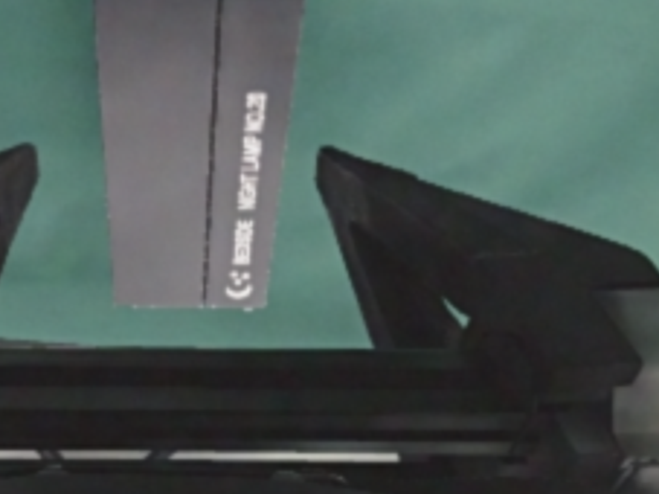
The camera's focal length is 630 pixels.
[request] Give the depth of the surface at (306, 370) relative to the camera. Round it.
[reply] About 9 centimeters.
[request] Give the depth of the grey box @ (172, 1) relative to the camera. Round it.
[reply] About 14 centimeters.
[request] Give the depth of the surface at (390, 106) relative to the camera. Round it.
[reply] About 28 centimeters.
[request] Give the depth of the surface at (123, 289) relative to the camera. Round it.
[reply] About 20 centimeters.
